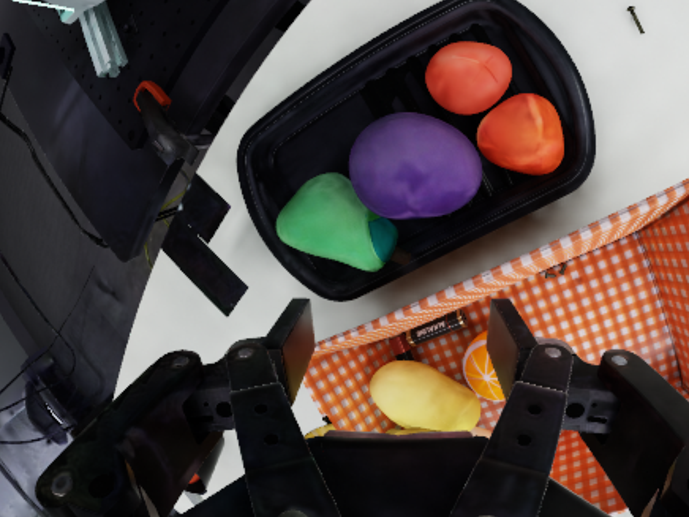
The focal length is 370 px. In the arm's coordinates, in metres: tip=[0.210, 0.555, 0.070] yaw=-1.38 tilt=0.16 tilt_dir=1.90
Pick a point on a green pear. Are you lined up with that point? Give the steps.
Green pear: at (326, 198)
Spot straight below the gripper: (431, 227)
Error right in the image ~ -0.064 m
Error up in the image ~ 0.030 m
Image right, in the arm's axes = (cos(yaw), sin(yaw)) = (cos(-1.38), sin(-1.38)) = (0.190, -0.982)
Image up, in the arm's axes = (-sin(yaw), cos(yaw)) = (0.982, 0.190)
Move = error right * image right + error up * image up = -0.064 * (0.190, -0.982) + 0.030 * (0.982, 0.190) = (0.017, 0.069) m
Target = tip + move = (0.210, 0.555) + (0.017, 0.069) = (0.227, 0.624) m
Distance to move = sqrt(0.017**2 + 0.069**2) = 0.071 m
Lined up (within 0.02 m)? 0.071 >= 0.02, so no
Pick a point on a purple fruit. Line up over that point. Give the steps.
Purple fruit: at (432, 150)
Spot straight below the gripper: (431, 227)
Error right in the image ~ 0.004 m
Error up in the image ~ 0.059 m
Image right, in the arm's axes = (cos(yaw), sin(yaw)) = (cos(-1.38), sin(-1.38)) = (0.190, -0.982)
Image up, in the arm's axes = (-sin(yaw), cos(yaw)) = (0.982, 0.190)
Move = error right * image right + error up * image up = 0.004 * (0.190, -0.982) + 0.059 * (0.982, 0.190) = (0.059, 0.007) m
Target = tip + move = (0.210, 0.555) + (0.059, 0.007) = (0.269, 0.562) m
Distance to move = sqrt(0.059**2 + 0.007**2) = 0.059 m
Lined up before the move (within 0.02 m)? 0.059 >= 0.02, so no
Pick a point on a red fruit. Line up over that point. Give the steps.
Red fruit: at (520, 130)
Spot straight below the gripper: (431, 227)
Error right in the image ~ 0.054 m
Error up in the image ~ 0.073 m
Image right, in the arm's axes = (cos(yaw), sin(yaw)) = (cos(-1.38), sin(-1.38)) = (0.190, -0.982)
Image up, in the arm's axes = (-sin(yaw), cos(yaw)) = (0.982, 0.190)
Move = error right * image right + error up * image up = 0.054 * (0.190, -0.982) + 0.073 * (0.982, 0.190) = (0.082, -0.039) m
Target = tip + move = (0.210, 0.555) + (0.082, -0.039) = (0.292, 0.516) m
Distance to move = sqrt(0.082**2 + (-0.039)**2) = 0.091 m
Lined up before the move (within 0.02 m)? 0.091 >= 0.02, so no
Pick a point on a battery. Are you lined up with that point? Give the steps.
Battery: at (435, 324)
Spot straight below the gripper: (431, 227)
Error right in the image ~ 0.006 m
Error up in the image ~ -0.070 m
Image right, in the arm's axes = (cos(yaw), sin(yaw)) = (cos(-1.38), sin(-1.38)) = (0.190, -0.982)
Image up, in the arm's axes = (-sin(yaw), cos(yaw)) = (0.982, 0.190)
Move = error right * image right + error up * image up = 0.006 * (0.190, -0.982) + (-0.070) * (0.982, 0.190) = (-0.068, -0.019) m
Target = tip + move = (0.210, 0.555) + (-0.068, -0.019) = (0.142, 0.536) m
Distance to move = sqrt((-0.068)**2 + (-0.019)**2) = 0.071 m
Lined up (within 0.02 m)? 0.071 >= 0.02, so no
